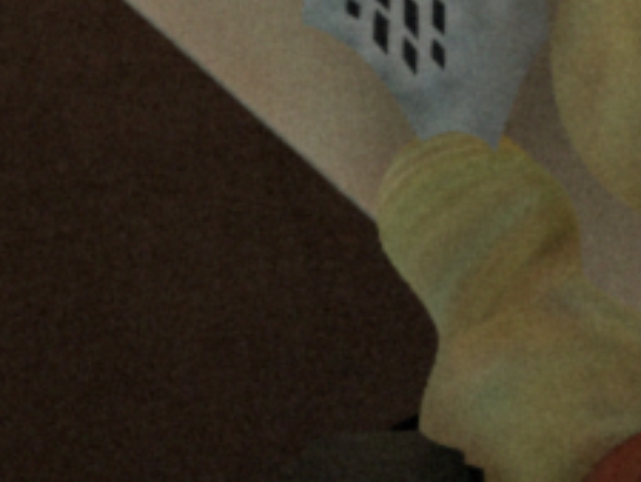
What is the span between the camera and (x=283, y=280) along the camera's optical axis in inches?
11.20

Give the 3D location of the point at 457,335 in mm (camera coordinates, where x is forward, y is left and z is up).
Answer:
(136, -10, -7)

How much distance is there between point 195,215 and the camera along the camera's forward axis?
28.4cm

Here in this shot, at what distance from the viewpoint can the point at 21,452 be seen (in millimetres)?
296

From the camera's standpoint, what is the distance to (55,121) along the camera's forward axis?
283 millimetres

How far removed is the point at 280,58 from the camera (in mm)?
175

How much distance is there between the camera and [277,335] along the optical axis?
0.940ft

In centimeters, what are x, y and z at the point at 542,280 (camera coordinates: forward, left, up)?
(13.5, -1.6, -0.3)

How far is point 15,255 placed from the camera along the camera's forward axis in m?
0.289

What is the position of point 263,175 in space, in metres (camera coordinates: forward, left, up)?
(0.281, 0.009, 0.010)

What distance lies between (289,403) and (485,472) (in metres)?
0.160

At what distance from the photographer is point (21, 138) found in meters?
0.284

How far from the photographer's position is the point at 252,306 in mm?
286
